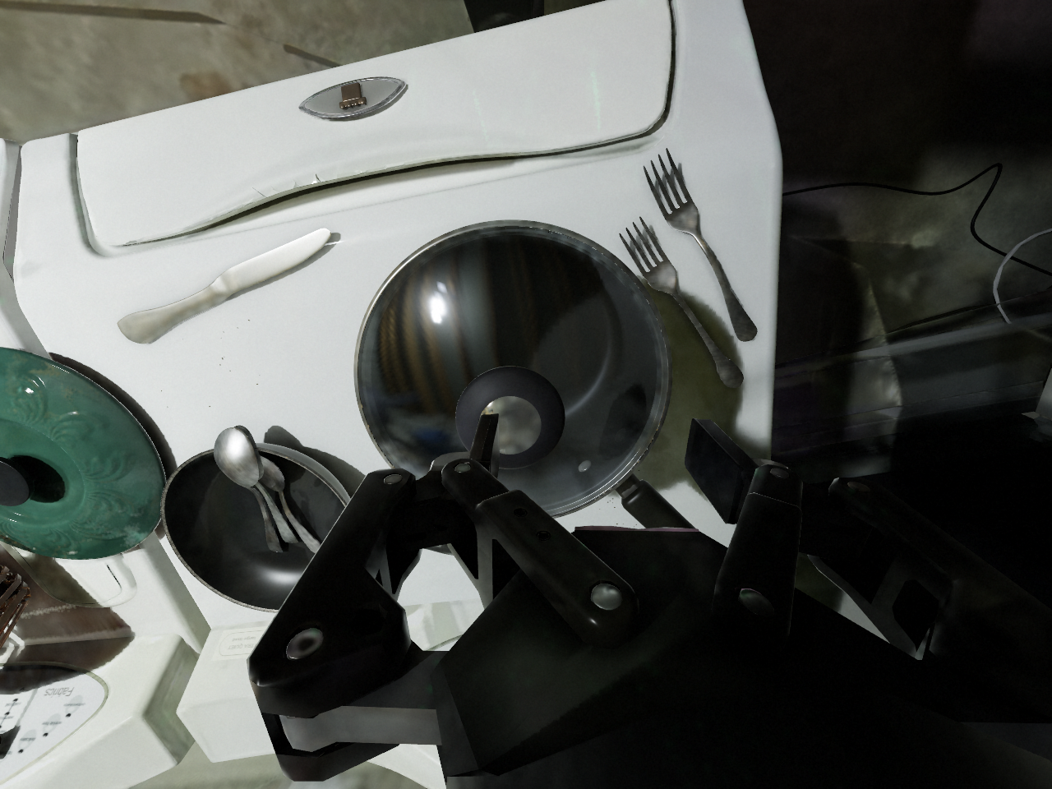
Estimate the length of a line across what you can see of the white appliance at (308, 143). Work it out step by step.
Actual size ~ 53.2 cm
Edges: (84, 199), (671, 55)
Apparent size = sqrt((671 - 84)**2 + (199 - 55)**2) = 604 px
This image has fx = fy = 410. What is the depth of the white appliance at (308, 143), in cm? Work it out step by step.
Distance from the camera = focal length * actual size / apparent size = 410 * 53.2 / 604 = 36.1 cm
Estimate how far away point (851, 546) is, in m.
0.110
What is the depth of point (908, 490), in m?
1.235
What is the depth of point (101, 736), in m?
0.440
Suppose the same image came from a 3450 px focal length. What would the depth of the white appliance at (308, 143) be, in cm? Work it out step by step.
Distance from the camera = focal length * actual size / apparent size = 3450 * 53.2 / 604 = 303.9 cm
